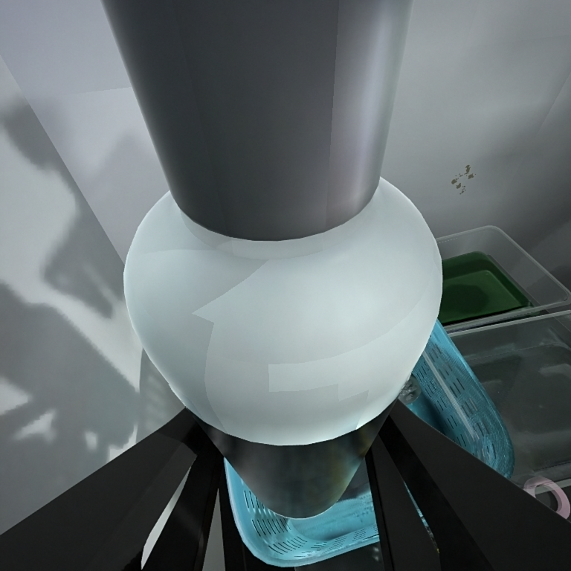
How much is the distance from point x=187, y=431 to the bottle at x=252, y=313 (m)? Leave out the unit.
0.057

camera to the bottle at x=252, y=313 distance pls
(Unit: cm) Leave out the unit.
3.4

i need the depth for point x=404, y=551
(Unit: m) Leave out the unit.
0.080

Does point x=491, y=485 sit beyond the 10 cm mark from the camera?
nope

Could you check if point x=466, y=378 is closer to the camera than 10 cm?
nope

